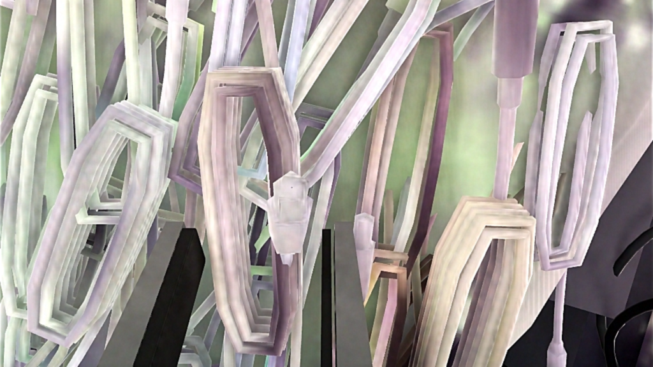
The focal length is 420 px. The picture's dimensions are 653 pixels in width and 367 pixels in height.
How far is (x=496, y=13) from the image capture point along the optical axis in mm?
78

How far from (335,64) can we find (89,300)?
92 mm

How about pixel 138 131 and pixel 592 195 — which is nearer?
pixel 138 131

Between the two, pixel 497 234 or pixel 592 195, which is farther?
pixel 592 195

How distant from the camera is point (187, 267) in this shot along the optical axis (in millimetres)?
89

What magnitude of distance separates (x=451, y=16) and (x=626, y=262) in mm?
204

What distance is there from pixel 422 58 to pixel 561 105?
0.040m

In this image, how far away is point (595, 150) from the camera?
12.3 cm

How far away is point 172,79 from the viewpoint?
99 mm

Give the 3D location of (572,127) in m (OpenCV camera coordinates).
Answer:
(0.072, -0.017, 0.122)

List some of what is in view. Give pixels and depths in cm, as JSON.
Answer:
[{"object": "hank", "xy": [41, 295], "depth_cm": 11.3}]

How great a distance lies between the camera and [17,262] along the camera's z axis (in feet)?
0.398

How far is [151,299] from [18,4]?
0.267ft

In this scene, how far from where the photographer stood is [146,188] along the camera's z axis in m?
0.100

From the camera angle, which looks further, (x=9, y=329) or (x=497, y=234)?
(x=9, y=329)

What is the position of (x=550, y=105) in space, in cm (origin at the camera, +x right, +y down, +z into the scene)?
(6.1, -2.1, 11.3)

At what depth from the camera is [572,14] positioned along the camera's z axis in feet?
0.373

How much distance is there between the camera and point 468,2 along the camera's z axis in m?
0.097
